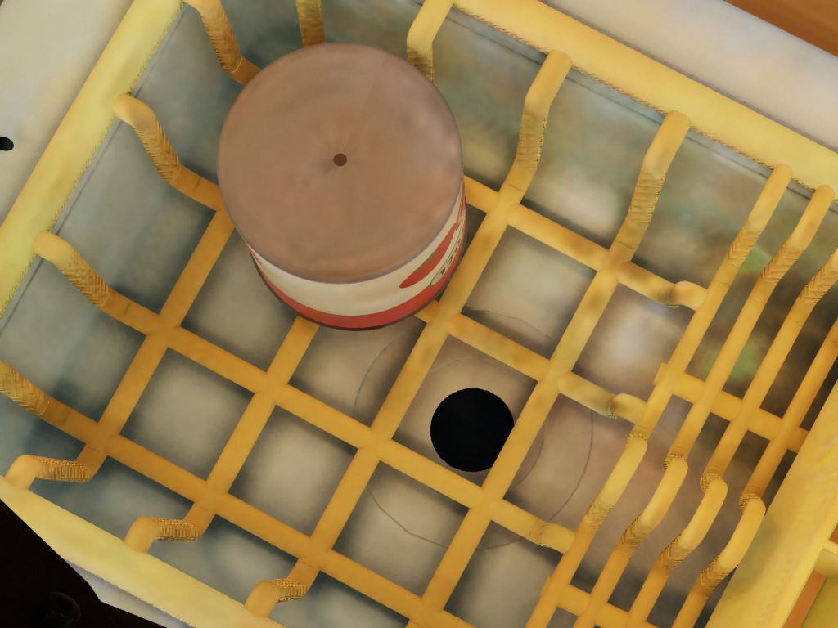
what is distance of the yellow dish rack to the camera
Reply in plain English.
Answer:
As far as I can tell, the yellow dish rack is 20.5 in from the camera.
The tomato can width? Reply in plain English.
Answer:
Width-wise, the tomato can comes in at 1.7 in.
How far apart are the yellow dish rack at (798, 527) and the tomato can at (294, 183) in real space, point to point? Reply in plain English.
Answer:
The yellow dish rack at (798, 527) and the tomato can at (294, 183) sit about 4.5 in from each other.
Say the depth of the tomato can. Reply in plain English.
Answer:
The tomato can lies at roughly 20.3 in from the camera.
